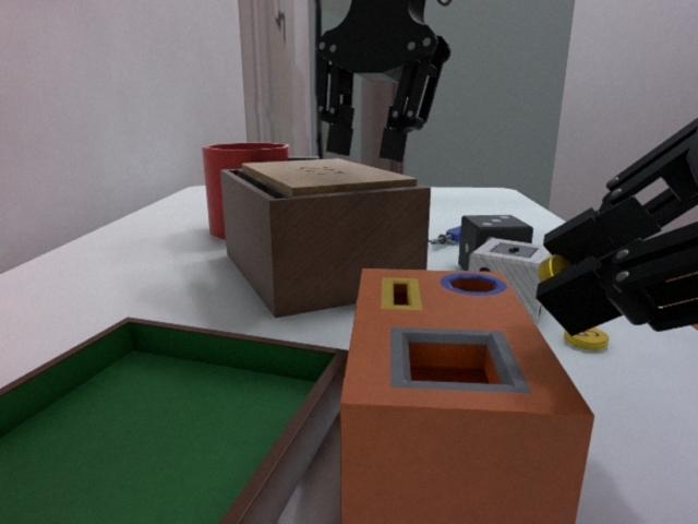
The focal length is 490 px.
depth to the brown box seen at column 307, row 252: 344 mm
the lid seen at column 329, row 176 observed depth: 386 mm
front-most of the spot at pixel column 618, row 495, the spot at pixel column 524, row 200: The spot at pixel column 618, row 495
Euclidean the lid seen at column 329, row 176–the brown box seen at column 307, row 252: 75 mm
